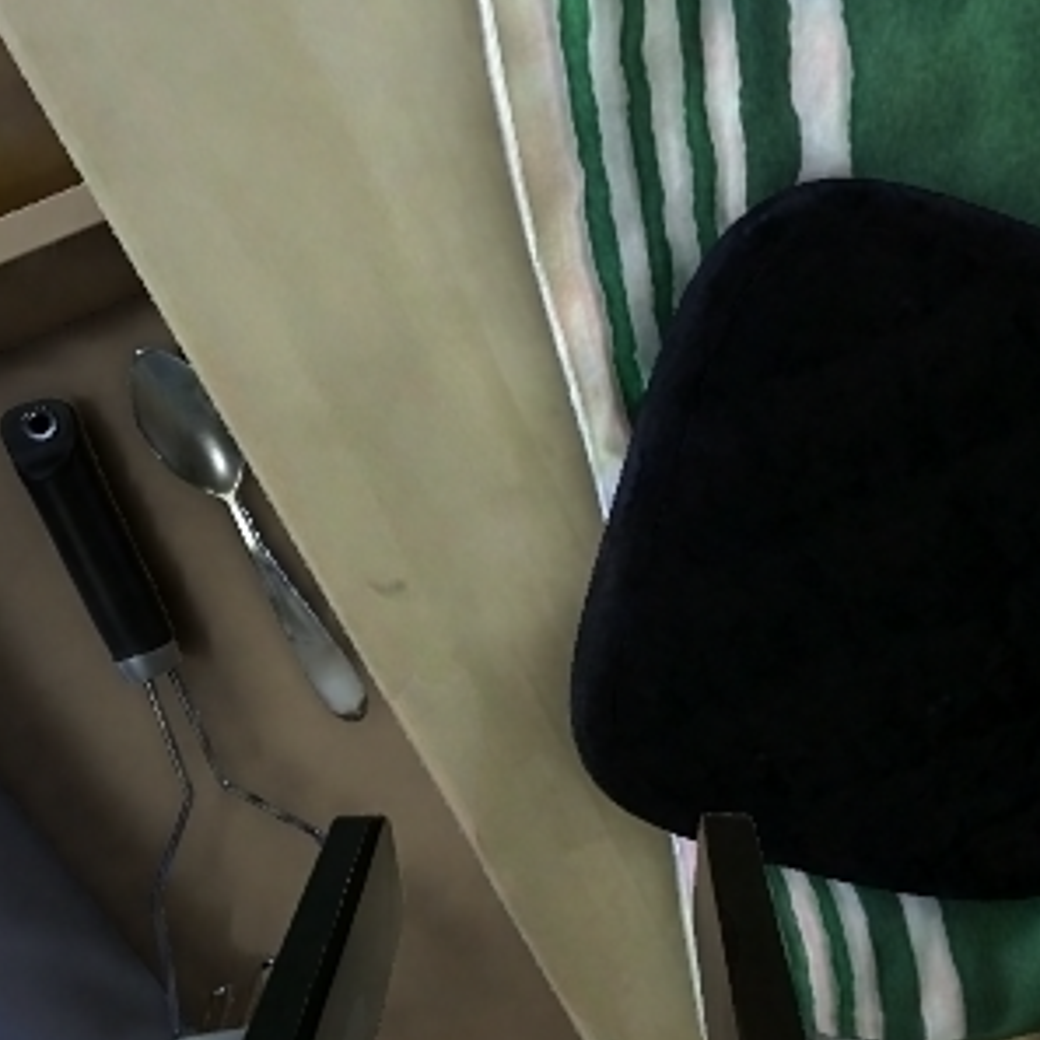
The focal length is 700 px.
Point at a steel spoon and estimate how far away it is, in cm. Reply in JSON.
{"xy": [169, 425], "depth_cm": 31.4}
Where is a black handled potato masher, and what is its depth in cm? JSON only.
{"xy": [117, 569], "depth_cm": 30.4}
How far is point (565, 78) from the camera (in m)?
0.129
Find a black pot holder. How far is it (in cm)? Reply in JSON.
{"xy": [915, 688], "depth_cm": 15.8}
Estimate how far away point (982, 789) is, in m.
0.170
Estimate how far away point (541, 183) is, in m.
0.132
